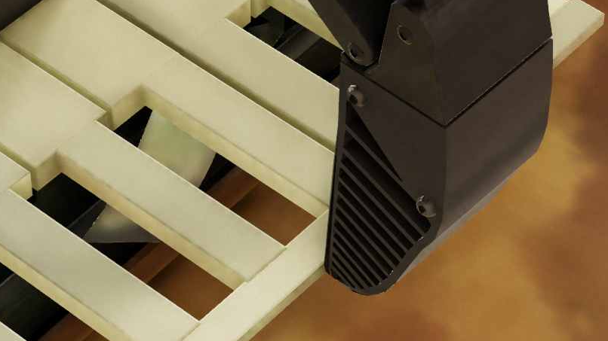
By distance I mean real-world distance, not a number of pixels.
The direct distance between the point at [198, 204] and the point at [227, 272] works out to 1.6 cm.
Measured from the camera, the point at [434, 111] is 39.0 cm away.
Going straight from the point at [434, 111] to the point at [494, 175] covers 2.7 cm.
The depth of the point at [227, 272] is 44.1 cm.
By my estimate, the point at [379, 4] is 39.4 cm from the camera.
